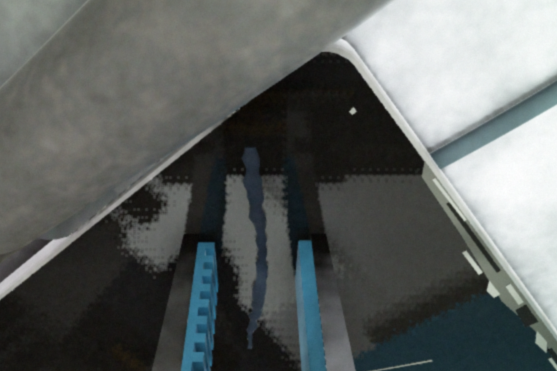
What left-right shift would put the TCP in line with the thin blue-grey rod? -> Right by 5.9 cm
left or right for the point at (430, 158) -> Right
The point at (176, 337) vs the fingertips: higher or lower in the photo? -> Lower
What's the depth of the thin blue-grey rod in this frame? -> 9.9 cm
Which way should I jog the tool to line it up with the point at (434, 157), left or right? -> Right
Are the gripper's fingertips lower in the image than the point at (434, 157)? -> Yes
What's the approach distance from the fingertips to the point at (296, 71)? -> 0.7 cm
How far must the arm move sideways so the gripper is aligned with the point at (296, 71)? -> Right by 0.8 cm
